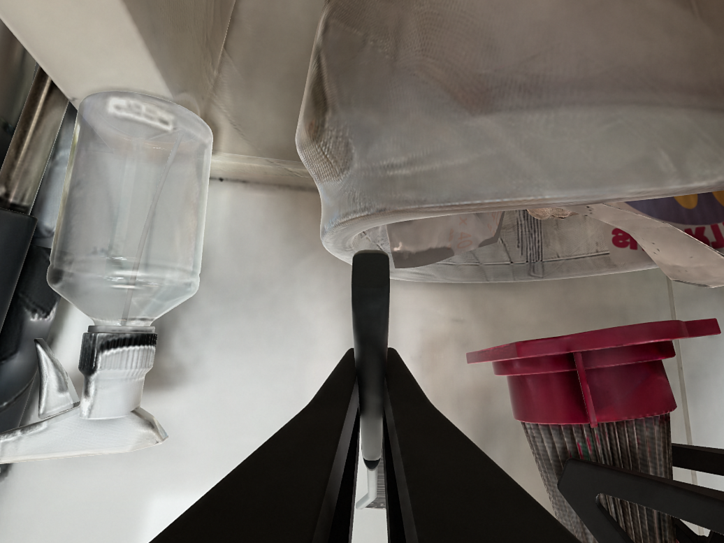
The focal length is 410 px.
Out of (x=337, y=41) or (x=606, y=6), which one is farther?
(x=337, y=41)

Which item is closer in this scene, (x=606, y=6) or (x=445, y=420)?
(x=445, y=420)

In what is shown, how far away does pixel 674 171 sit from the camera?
116 millimetres

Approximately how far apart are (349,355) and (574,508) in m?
0.136

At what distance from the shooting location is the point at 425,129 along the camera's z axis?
149 millimetres

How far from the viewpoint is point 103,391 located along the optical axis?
240 mm

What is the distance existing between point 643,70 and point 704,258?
0.625 feet

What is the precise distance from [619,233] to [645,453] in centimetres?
19.5

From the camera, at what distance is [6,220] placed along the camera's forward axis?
0.789 ft

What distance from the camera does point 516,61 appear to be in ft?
0.455

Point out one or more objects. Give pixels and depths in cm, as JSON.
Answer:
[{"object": "long pale paper strip", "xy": [688, 251], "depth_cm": 24.9}, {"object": "clear spray bottle", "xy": [103, 270], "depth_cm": 22.6}]

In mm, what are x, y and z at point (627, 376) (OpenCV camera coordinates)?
(113, 44, 170)

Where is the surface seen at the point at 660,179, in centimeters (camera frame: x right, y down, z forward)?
(8.9, -2.8, 11.6)

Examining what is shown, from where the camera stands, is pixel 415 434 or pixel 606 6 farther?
pixel 606 6

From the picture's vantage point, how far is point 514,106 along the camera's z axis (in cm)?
13.5

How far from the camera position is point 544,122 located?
0.130 metres

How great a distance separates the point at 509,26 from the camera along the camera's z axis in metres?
0.143

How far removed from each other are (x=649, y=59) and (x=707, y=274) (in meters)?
0.220
